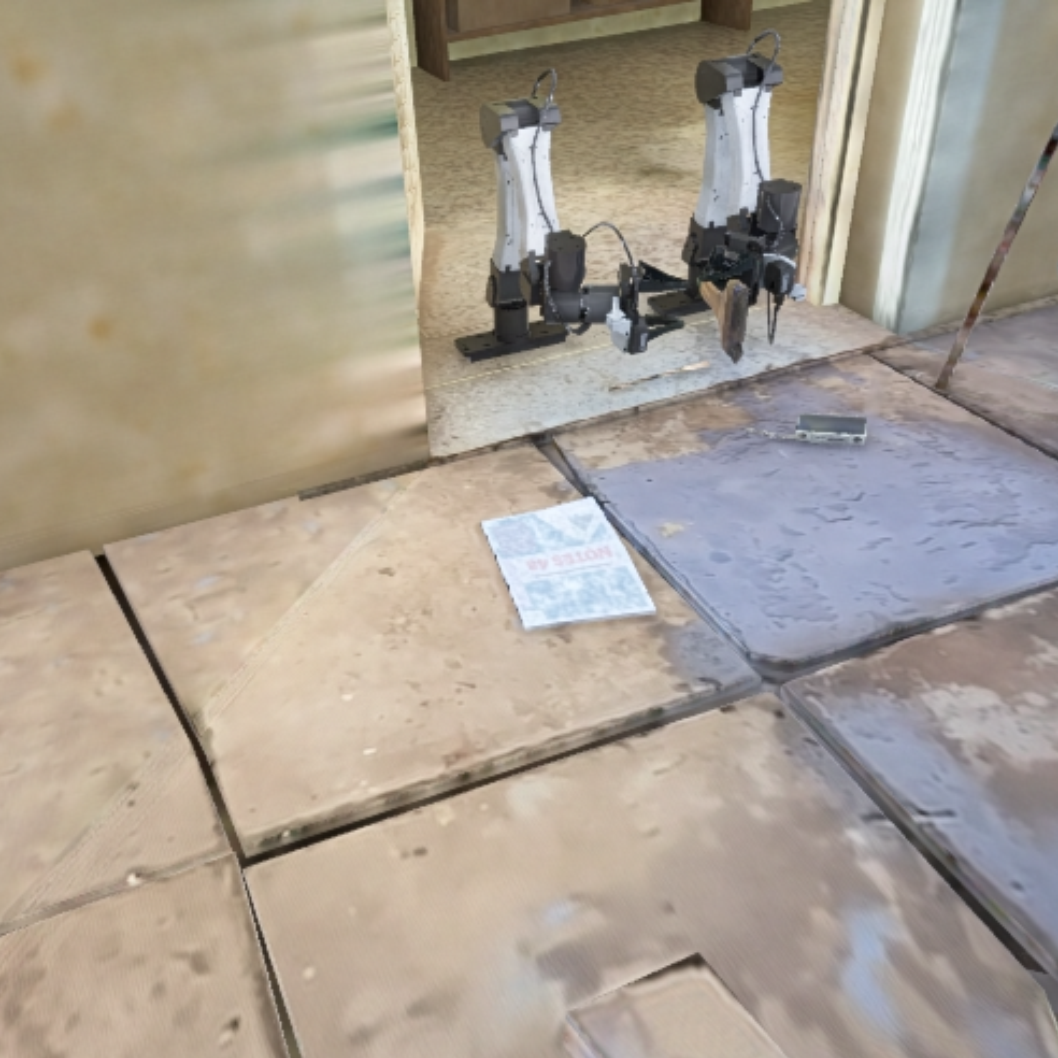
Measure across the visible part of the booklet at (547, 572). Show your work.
Real size ≈ 16.6 cm
Opposite edges: (505, 582), (627, 554)
Size in the image = √((627 - 505)² + (582 - 554)²) = 125 px
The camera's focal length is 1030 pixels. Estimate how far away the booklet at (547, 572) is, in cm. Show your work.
Depth = focal length × real size / size in the image = 1030 × 16.6 / 125 = 136.8 cm
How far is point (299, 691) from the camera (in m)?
1.21
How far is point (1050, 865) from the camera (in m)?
0.92
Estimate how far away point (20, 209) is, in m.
1.22
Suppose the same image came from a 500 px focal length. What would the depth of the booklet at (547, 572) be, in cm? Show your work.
Depth = focal length × real size / size in the image = 500 × 16.6 / 125 = 66.4 cm
